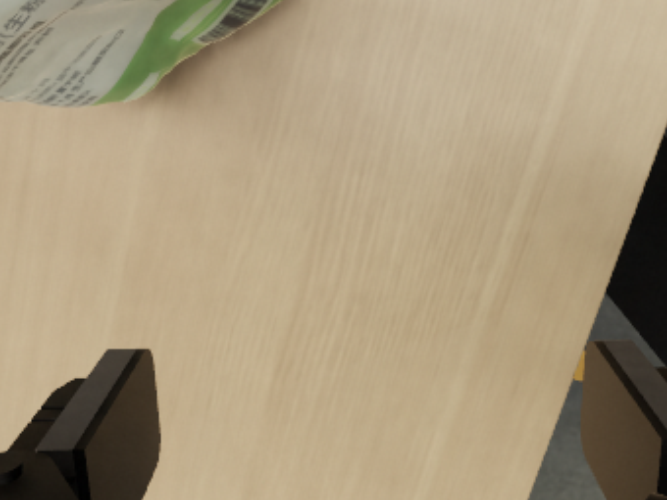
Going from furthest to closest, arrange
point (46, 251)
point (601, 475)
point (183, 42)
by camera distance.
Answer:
1. point (46, 251)
2. point (183, 42)
3. point (601, 475)

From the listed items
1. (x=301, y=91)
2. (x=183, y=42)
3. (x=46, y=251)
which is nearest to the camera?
(x=183, y=42)

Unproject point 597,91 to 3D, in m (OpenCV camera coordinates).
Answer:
(0.130, -0.078, 0.419)

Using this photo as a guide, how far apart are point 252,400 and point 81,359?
9.5 cm

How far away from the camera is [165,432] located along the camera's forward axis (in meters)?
0.48

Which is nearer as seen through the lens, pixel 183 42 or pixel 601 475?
pixel 601 475

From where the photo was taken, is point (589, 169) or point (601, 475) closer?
point (601, 475)

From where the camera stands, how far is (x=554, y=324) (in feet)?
1.50

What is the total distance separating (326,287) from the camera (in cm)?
45.3

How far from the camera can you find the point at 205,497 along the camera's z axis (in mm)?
492

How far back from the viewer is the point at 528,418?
0.47 metres

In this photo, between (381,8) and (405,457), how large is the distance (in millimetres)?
244

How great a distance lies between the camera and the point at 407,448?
1.576 ft

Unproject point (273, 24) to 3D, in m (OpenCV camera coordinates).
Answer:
(-0.029, -0.109, 0.414)

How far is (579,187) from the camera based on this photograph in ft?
1.42

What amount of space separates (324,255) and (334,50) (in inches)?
4.14

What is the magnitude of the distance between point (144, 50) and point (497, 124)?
6.85 inches

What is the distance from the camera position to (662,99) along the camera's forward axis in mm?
420

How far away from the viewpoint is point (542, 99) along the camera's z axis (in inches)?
16.59

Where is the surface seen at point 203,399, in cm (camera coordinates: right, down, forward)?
(-7.2, 8.2, 47.4)

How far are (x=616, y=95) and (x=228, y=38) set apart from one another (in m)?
0.19

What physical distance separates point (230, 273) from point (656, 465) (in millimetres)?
354

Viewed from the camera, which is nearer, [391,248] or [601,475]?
[601,475]
